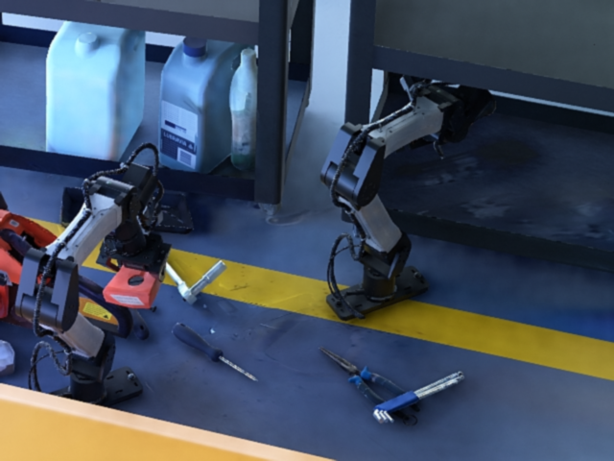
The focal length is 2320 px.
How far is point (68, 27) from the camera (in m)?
4.53
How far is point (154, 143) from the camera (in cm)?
473.2
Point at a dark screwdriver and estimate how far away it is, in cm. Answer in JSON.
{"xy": [196, 339], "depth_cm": 435.2}
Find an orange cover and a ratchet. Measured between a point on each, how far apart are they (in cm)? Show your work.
Orange cover: at (126, 281), depth ≈ 424.2 cm
Ratchet: at (191, 297), depth ≈ 443.7 cm
Gap in the image plane ≈ 11.5 cm
Depth gap = 443.7 − 424.2 = 19.5 cm
Straight-line distance = √(gap in the image plane² + depth gap²) = √(11.5² + 19.5²) = 22.6 cm
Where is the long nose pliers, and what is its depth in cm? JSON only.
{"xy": [370, 393], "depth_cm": 427.9}
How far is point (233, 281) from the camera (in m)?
4.52
